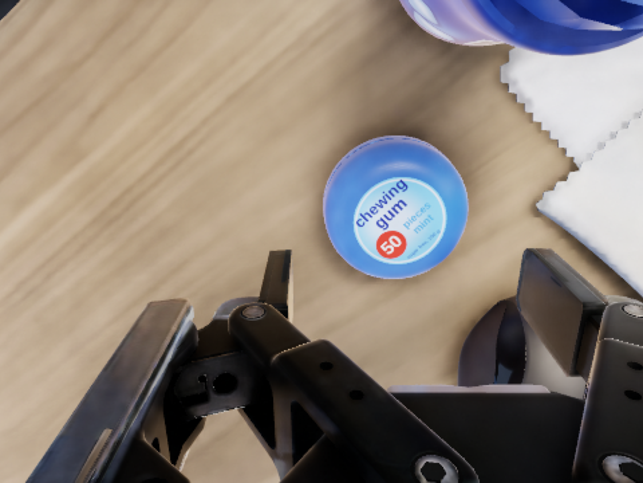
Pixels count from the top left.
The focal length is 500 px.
The camera sees the spot at (519, 102) at a depth of 185 mm.
Going straight from the spot at (415, 381) to the spot at (519, 102) covers 129 mm.
From the lens, the spot at (496, 435) is about 83 mm away.
The distance from the camera to the spot at (48, 74) is 178 mm.
The range from the camera to the spot at (252, 2) is 170 mm.
The spot at (48, 74) lies at a distance from the spot at (496, 435) of about 184 mm.
The range offset of the spot at (415, 381) beyond the spot at (154, 380) is 145 mm.
The distance between the lens and the spot at (348, 346) is 226 mm.
